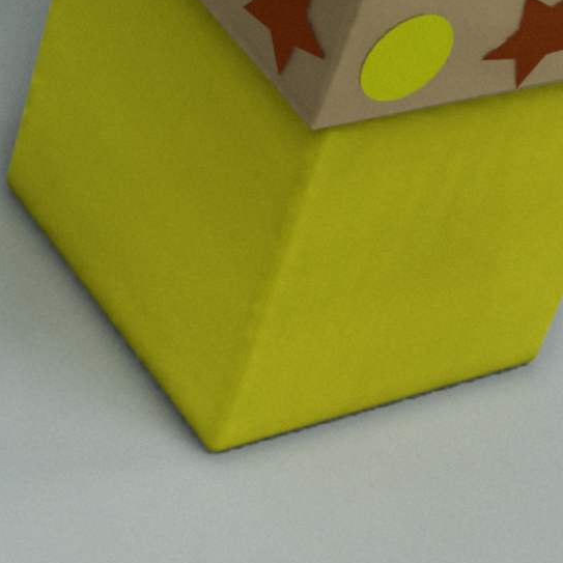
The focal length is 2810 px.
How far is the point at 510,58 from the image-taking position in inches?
11.57

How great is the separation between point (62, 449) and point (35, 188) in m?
0.039

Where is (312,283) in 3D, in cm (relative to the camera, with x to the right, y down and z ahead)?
(0.3, 0.0, 30.7)

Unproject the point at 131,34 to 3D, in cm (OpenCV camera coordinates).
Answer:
(-1.7, -2.7, 31.5)

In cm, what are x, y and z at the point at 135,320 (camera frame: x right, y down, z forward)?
(-1.7, 0.5, 32.7)

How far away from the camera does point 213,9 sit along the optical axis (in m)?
0.295

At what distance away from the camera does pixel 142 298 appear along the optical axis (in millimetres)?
325

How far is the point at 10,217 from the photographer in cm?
34.3

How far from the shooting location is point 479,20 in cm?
28.7

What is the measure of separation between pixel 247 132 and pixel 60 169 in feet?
0.133

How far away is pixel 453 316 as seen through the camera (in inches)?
12.93

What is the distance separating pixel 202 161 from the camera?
30.8 cm

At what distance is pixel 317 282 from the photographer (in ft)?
1.009

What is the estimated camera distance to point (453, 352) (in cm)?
33.4
